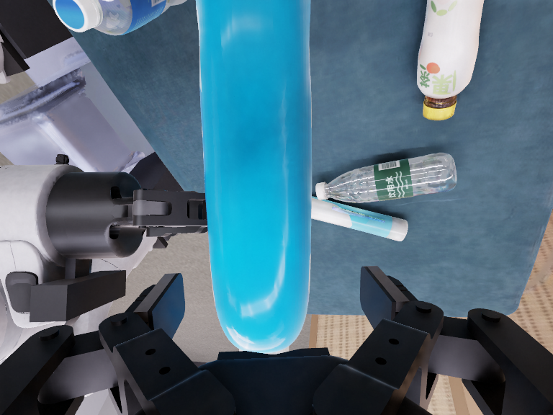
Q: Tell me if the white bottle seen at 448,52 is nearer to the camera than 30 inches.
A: Yes.
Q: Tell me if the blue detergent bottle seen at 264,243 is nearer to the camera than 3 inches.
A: No.
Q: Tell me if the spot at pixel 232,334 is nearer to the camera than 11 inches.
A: Yes.
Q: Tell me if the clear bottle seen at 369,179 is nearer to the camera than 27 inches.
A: Yes.
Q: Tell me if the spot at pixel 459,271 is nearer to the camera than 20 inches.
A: No.
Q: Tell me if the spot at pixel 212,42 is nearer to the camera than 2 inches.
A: No.
